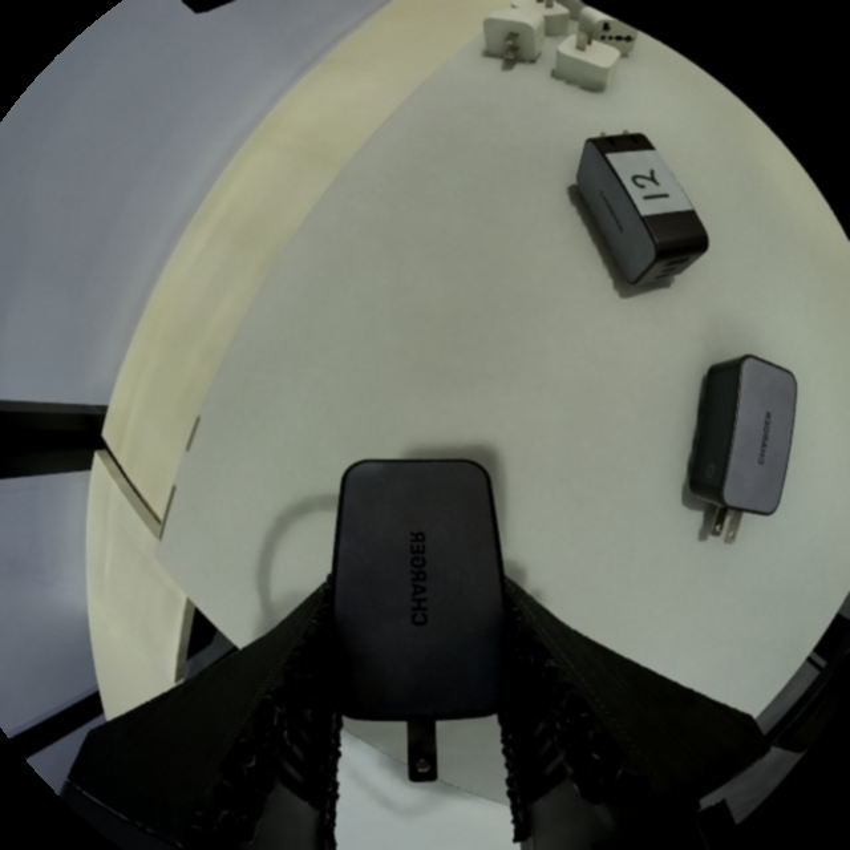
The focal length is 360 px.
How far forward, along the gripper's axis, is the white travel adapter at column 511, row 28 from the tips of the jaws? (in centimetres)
12.7
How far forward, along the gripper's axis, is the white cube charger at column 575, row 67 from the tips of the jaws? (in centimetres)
12.1
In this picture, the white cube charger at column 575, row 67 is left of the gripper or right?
right
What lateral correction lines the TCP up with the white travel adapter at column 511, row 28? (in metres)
0.061 to the right
